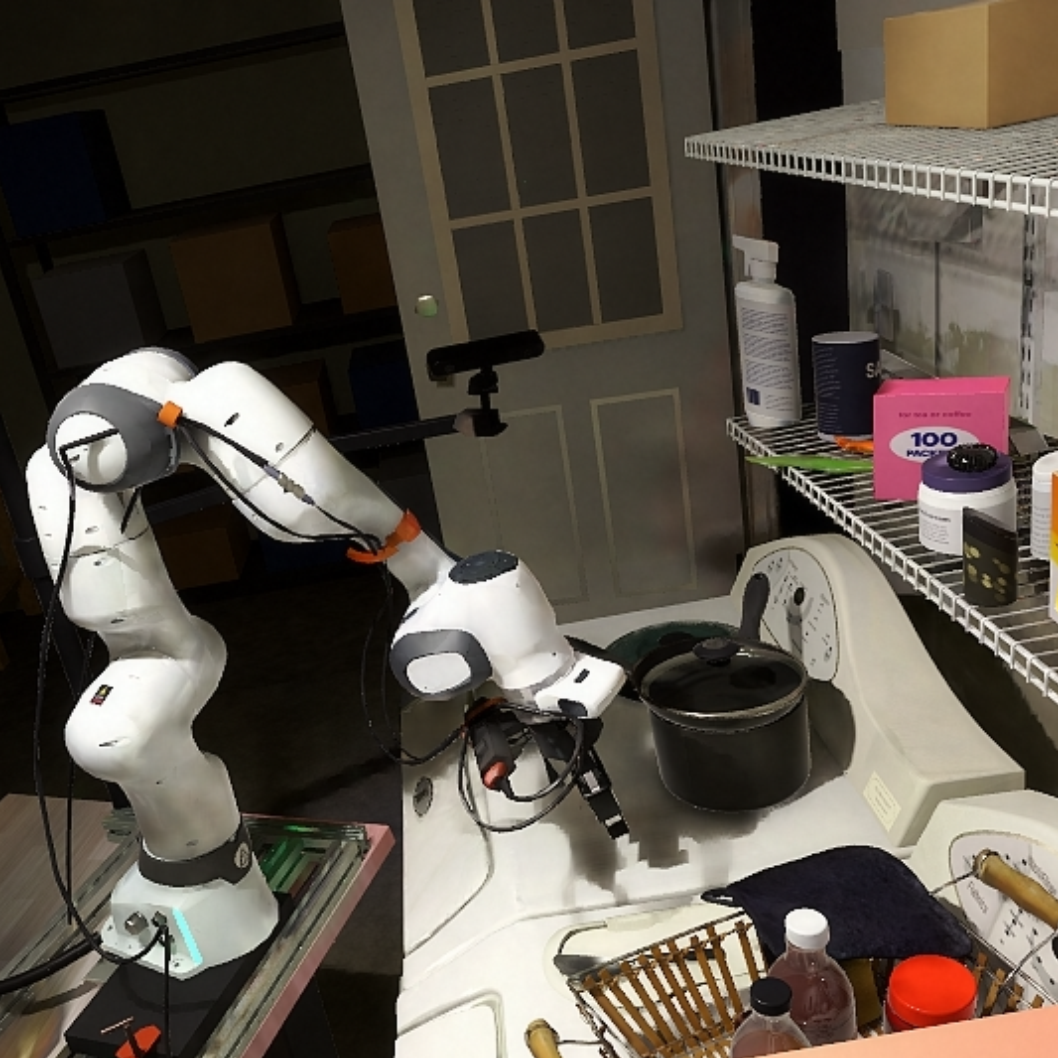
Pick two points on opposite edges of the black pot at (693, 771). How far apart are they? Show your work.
Physical size ~ 17.6 cm
Opposite edges: (657, 763), (809, 748)
Apparent size = sqrt((809 - 657)**2 + (763 - 748)**2) = 153 px
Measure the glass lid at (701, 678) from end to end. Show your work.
Physical size ~ 18.9 cm
Opposite edges: (643, 678), (807, 678)
Apparent size = 807 - 643 = 164 px
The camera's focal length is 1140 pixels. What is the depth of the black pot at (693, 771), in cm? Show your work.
Distance = focal length * physical size / apparent size = 1140 * 17.6 / 153 = 131.1 cm
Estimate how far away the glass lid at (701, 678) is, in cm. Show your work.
Distance = focal length * physical size / apparent size = 1140 * 18.9 / 164 = 131.4 cm
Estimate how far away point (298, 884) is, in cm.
156.2
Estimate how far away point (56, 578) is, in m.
1.183
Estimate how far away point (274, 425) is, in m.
1.089
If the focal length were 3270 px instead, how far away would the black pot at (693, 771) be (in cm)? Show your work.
Distance = focal length * physical size / apparent size = 3270 * 17.6 / 153 = 376.2 cm
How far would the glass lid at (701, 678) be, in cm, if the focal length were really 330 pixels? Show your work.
Distance = focal length * physical size / apparent size = 330 * 18.9 / 164 = 38.0 cm
